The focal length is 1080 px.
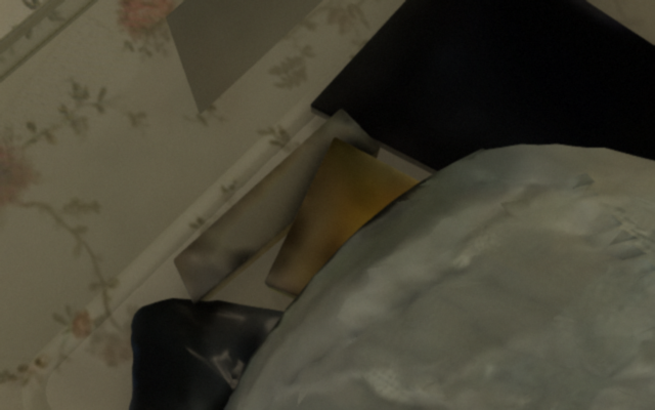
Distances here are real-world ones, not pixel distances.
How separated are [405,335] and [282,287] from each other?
0.374 ft

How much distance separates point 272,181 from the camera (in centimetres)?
55.7

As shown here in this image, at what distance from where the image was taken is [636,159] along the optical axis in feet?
1.495

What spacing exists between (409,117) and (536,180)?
139 mm

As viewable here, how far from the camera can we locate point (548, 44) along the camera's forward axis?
23.44 inches

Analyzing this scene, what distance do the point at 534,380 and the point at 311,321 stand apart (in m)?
0.112

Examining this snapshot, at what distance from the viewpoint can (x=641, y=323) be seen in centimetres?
38.9

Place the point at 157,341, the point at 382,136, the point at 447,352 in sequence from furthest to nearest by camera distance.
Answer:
the point at 382,136 → the point at 157,341 → the point at 447,352

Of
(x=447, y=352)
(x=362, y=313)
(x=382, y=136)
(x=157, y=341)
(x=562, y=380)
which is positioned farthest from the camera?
(x=382, y=136)

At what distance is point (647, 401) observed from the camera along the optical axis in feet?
1.193

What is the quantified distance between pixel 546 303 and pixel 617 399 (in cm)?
5.3

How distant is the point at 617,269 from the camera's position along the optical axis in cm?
40.9

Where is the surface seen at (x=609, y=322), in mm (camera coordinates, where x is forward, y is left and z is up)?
(394, -103, -43)

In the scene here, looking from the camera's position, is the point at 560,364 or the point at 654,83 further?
the point at 654,83

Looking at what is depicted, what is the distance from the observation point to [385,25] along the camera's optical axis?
0.594 m

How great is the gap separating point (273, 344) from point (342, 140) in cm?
12.0

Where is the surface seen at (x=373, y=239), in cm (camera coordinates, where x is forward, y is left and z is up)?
(47.8, -2.0, -1.5)

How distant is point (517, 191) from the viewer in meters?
0.457

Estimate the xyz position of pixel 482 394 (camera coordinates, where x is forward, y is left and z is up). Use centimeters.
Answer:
(40.3, -5.8, -7.0)

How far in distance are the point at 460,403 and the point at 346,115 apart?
20.7 centimetres

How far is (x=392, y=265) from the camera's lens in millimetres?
454

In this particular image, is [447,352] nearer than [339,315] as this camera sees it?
Yes

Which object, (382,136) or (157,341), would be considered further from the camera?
(382,136)
